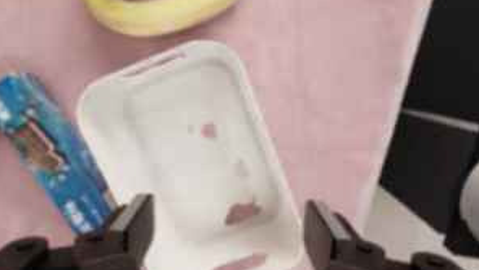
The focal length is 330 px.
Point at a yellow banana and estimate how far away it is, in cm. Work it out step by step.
Position in the image: (175, 13)
Endpoints: (82, 2), (231, 5)
Apparent size = √((231 - 82)² + (5 - 2)²) = 149 px
True size ≈ 16.1 cm
Distance from the camera = focal length × true size / apparent size = 330 × 16.1 / 149 = 35.7 cm
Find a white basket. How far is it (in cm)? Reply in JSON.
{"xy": [230, 167], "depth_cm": 42.6}
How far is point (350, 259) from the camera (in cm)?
9.7
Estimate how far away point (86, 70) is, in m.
0.409
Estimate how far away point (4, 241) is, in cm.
45.8
